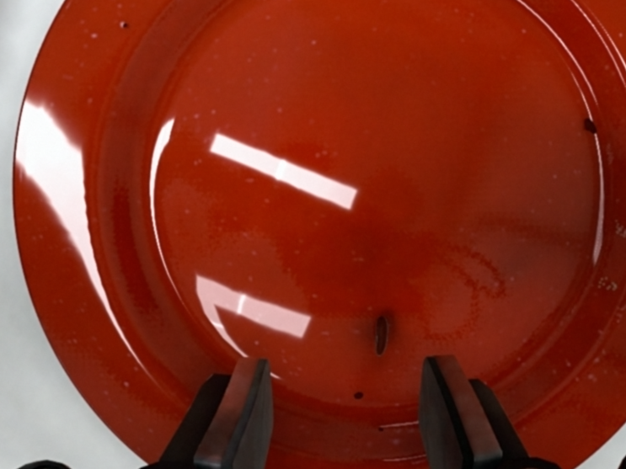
**Looking down from my wrist, is the surface at 42,214 off to my left?**
Yes.

**How far off is the surface at 345,45 from the hand's fingertips (inches)? Just the number.**
4.0

**I need the approach-axis distance from the fingertips to the surface at 42,214. (Unit: inches) Just the number.**
1.1

